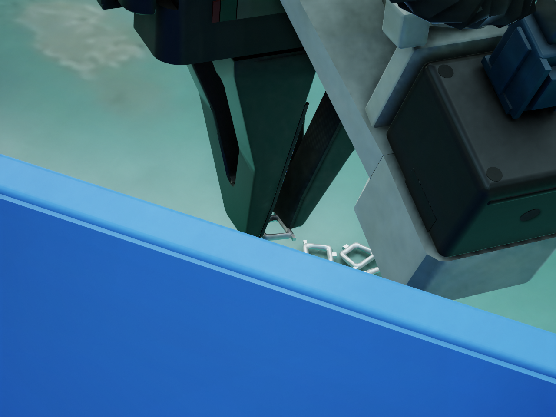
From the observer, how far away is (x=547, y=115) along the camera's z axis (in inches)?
10.70

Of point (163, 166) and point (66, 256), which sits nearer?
point (66, 256)

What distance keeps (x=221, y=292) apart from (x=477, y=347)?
42 mm

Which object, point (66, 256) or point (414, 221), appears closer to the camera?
point (66, 256)

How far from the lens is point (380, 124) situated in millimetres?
290

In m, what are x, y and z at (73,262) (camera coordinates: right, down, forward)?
(-0.034, 0.009, 0.249)

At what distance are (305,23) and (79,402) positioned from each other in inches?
3.45

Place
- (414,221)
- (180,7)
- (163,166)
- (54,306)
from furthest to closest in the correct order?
(163,166) → (180,7) → (414,221) → (54,306)

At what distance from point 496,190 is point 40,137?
0.242 metres

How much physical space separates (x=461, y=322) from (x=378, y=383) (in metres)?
0.017

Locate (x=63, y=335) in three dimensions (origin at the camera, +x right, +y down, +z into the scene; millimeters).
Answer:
(-37, 22, 261)

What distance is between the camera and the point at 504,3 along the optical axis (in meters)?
0.204

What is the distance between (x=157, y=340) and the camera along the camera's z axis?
252mm

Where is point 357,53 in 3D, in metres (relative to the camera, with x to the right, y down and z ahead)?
(0.016, -0.030, 0.298)

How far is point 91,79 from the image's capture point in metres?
0.502

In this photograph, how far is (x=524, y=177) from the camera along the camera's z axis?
264mm

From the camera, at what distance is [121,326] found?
0.253 metres

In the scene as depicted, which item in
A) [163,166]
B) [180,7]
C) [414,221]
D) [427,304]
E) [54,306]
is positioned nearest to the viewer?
[427,304]

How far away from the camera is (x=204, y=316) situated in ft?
0.799

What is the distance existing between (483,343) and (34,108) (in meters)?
0.289

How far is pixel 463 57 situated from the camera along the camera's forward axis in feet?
0.900

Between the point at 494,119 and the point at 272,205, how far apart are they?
12.2 cm

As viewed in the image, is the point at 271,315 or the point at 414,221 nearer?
the point at 271,315
